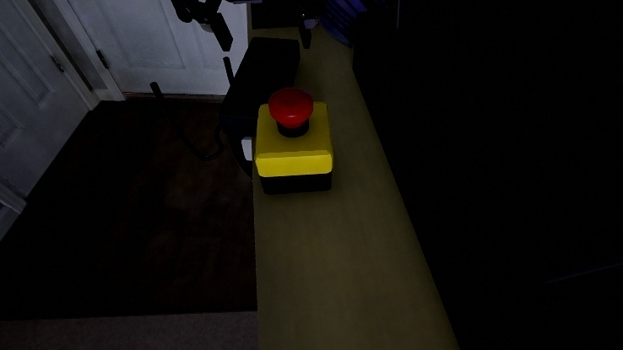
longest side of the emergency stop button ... 10.0 cm
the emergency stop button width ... 6.7 cm
